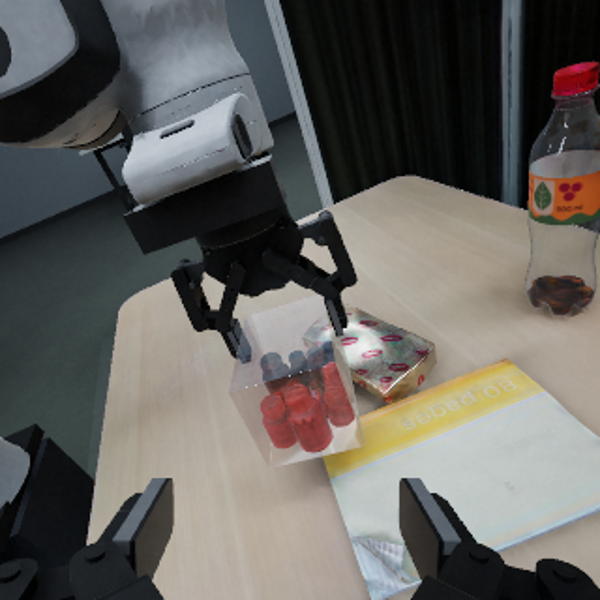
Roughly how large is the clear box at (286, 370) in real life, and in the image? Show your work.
Real size ≈ 13.2 cm
Opposite edges: (271, 309), (309, 459)
Apparent size = √((309 - 271)² + (459 - 309)²) = 155 px
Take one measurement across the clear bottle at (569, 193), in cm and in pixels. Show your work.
Real size ≈ 21.3 cm
Opposite edges: (566, 314), (573, 94)
Apparent size = √((573 - 566)² + (314 - 94)²) = 220 px
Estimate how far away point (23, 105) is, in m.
0.21
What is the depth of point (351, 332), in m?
0.46
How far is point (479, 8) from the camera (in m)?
0.79
